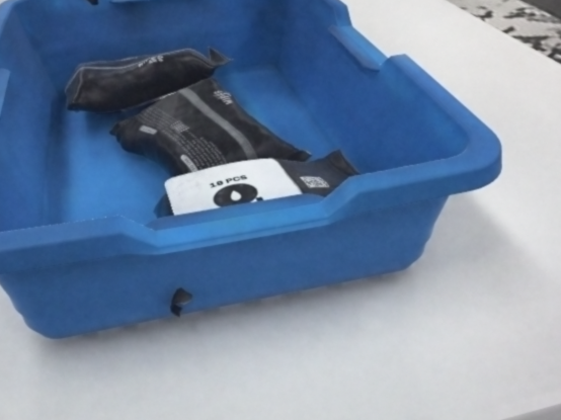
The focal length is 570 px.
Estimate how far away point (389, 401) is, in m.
0.234
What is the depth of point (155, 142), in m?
0.361
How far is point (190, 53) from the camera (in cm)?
41.8
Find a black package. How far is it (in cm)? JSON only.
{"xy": [98, 79], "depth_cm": 40.7}
